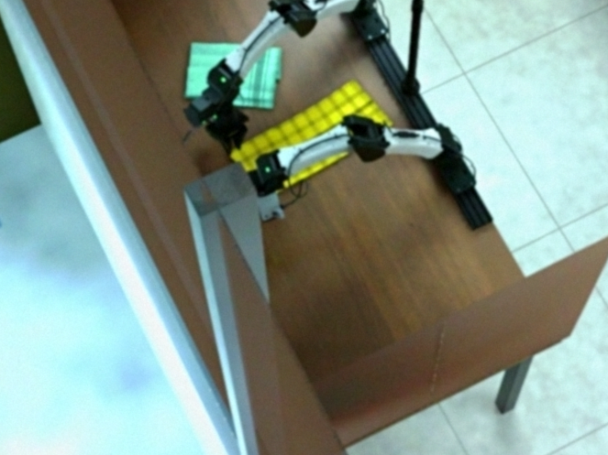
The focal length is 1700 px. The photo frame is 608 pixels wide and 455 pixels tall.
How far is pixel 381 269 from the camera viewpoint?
171.73 inches

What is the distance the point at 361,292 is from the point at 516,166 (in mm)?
1129

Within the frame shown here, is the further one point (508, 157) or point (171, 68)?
point (508, 157)

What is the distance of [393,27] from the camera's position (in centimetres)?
546.1

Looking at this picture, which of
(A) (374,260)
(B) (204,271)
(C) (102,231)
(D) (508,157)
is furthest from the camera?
(D) (508,157)

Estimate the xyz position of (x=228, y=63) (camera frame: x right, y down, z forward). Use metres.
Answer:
(-0.187, -0.408, 4.219)

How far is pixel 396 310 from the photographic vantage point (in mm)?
4321

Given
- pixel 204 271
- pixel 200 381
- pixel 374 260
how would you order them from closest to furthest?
pixel 204 271 → pixel 200 381 → pixel 374 260

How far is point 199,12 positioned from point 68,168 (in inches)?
27.08

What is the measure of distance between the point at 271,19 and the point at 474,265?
819 mm

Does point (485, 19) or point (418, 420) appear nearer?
point (418, 420)

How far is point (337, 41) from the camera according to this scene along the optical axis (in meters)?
4.603

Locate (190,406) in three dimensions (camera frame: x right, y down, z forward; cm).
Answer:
(-30.0, 47.4, 448.0)

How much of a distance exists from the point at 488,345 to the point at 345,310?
0.507m

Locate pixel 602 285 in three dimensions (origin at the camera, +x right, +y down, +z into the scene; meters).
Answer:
(0.908, 0.176, 5.130)

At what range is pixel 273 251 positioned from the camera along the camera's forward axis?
4.385 metres

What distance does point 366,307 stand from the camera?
4.326m

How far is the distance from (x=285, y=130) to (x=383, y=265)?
1.497ft

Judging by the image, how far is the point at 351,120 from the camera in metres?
4.086

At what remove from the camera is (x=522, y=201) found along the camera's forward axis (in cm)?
523.4

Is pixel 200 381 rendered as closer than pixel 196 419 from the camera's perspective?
Yes

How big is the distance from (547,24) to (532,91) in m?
0.247

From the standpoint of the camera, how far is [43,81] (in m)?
4.159
